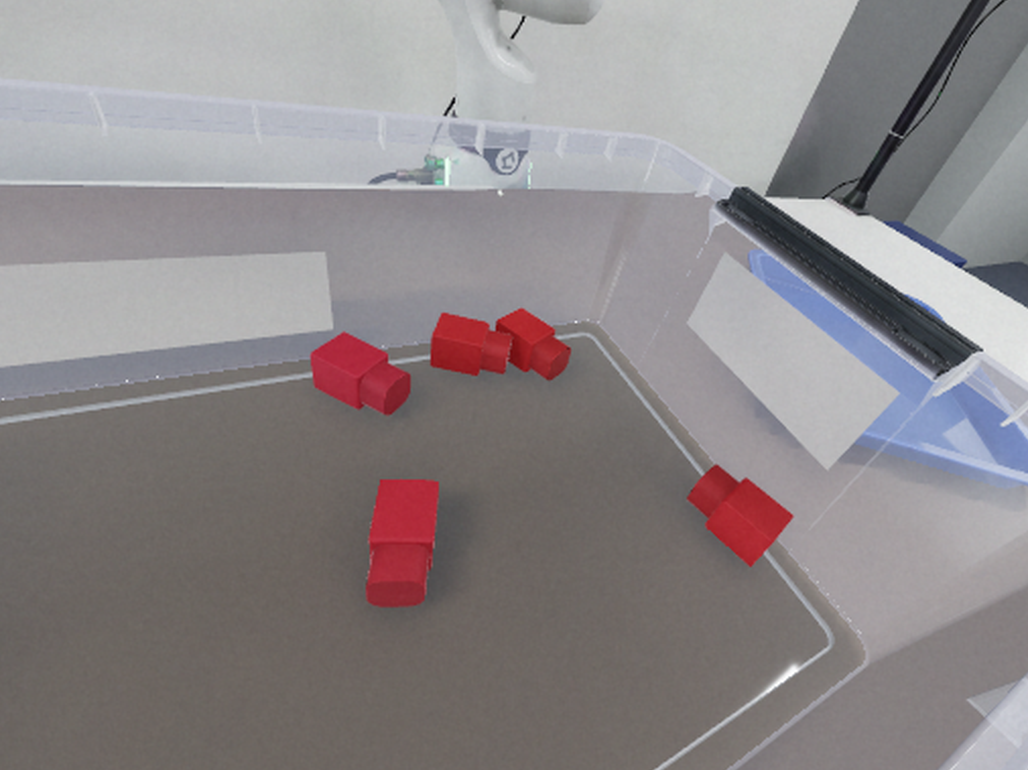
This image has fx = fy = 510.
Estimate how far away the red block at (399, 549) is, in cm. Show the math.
True span ≈ 6.4 cm
Endpoints: (395, 607), (406, 479)
Span in the image = √((406 - 395)² + (607 - 479)²) = 128 px
Distance = focal length · true span / span in the image = 510 · 6.4 / 128 = 25.5 cm
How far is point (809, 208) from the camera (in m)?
1.001
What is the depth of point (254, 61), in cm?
95.0
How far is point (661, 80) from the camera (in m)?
1.372
